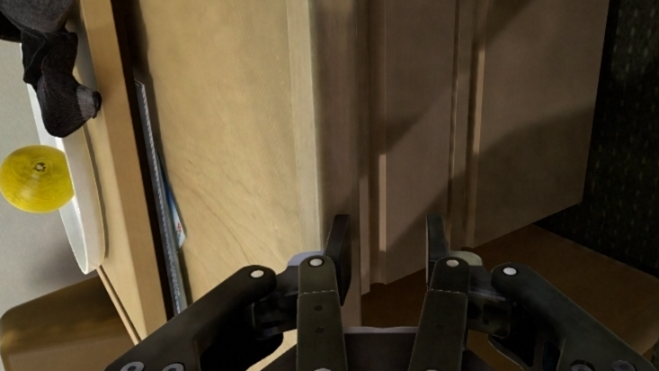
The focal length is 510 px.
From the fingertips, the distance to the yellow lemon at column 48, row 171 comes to 40.0 centimeters.
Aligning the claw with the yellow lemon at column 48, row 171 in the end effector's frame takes 31.4 centimeters to the left and 6.1 centimeters down.
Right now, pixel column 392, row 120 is 31.6 centimeters from the gripper tips.
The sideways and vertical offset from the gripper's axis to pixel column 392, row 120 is 0.5 centimeters to the left and 3.3 centimeters down.
